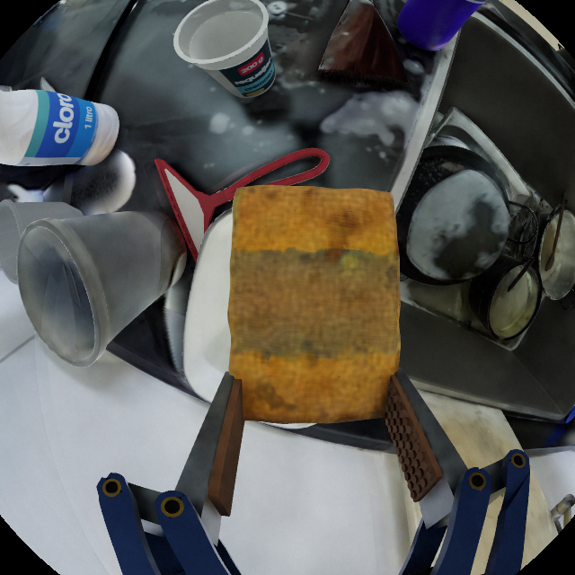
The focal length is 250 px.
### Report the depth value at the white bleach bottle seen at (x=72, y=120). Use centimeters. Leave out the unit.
14.5

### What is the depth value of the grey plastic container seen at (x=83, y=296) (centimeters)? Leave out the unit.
20.3

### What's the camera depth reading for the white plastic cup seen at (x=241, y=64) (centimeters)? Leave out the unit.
13.1

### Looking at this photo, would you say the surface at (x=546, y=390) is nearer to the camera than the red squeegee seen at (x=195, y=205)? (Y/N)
N

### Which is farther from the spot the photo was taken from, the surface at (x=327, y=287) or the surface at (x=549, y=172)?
surface at (x=549, y=172)

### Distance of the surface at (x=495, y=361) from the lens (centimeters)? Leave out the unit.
46.8

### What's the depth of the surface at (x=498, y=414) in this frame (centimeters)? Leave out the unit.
29.3

